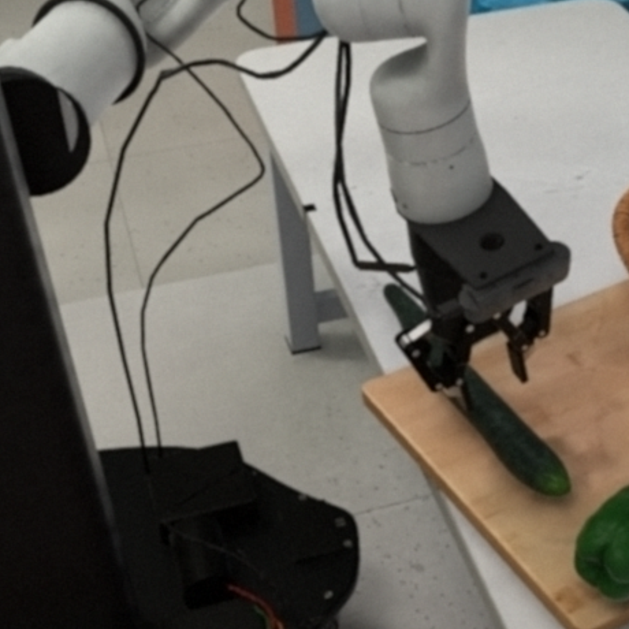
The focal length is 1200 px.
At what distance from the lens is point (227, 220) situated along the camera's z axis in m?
2.44

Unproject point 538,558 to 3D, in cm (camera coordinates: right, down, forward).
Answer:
(18.4, 20.1, 96.8)

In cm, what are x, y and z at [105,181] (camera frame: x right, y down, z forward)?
(-43.5, -27.7, 260.0)

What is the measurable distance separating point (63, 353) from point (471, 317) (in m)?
0.35

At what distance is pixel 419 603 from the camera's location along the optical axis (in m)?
1.60

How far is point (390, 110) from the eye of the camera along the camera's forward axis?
2.765 ft

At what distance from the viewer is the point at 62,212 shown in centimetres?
250.8

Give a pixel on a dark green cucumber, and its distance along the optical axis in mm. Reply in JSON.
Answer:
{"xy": [507, 443], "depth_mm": 1030}

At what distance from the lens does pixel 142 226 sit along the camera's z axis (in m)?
2.44

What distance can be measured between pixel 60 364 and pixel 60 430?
6.0 cm

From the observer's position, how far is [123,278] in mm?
2299

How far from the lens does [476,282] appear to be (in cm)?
84.3

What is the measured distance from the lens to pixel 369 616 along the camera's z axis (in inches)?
62.75
